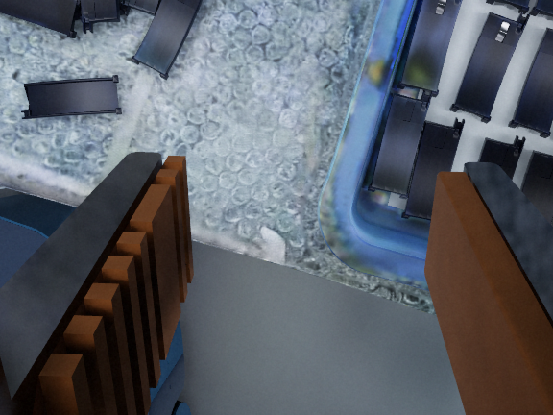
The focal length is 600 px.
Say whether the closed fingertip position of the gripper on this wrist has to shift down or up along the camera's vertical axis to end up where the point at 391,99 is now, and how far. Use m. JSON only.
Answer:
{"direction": "up", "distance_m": 0.059}

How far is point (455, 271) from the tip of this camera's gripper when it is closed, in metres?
0.020

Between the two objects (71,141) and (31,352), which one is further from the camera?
(71,141)

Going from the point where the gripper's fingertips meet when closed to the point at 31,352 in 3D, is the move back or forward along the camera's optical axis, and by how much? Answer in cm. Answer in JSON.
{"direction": "back", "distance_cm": 3.3}

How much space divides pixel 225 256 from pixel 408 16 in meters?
0.833

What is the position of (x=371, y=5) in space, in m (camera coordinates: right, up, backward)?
(0.051, 0.109, -0.323)

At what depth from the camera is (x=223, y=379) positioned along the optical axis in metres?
1.110

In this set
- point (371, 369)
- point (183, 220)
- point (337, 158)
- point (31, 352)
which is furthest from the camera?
point (371, 369)

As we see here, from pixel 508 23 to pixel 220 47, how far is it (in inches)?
5.97

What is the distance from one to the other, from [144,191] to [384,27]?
0.246 meters

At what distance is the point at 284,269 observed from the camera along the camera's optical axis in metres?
1.078

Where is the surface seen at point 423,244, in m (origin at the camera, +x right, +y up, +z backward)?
(0.080, -0.020, -0.323)

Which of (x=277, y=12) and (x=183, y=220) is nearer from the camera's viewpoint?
(x=183, y=220)

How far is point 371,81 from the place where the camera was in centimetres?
28.9

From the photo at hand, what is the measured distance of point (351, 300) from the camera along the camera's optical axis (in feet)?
3.527

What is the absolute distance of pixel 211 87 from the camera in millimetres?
334

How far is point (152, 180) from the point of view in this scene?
0.066 metres

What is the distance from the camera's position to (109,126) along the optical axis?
0.341 metres

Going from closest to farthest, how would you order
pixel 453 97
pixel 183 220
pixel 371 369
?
pixel 183 220 → pixel 453 97 → pixel 371 369

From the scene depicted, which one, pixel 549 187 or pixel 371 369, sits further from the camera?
pixel 371 369

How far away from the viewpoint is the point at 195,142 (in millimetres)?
338

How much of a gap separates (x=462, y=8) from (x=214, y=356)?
903mm

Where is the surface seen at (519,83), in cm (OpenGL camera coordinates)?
(12.9, 6.6, -31.5)

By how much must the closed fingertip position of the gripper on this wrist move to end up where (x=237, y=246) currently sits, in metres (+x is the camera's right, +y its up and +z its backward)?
(-0.026, -0.021, -0.271)

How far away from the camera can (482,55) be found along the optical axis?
0.309m

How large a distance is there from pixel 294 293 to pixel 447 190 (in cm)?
103.0

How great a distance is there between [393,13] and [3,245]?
69.4 cm
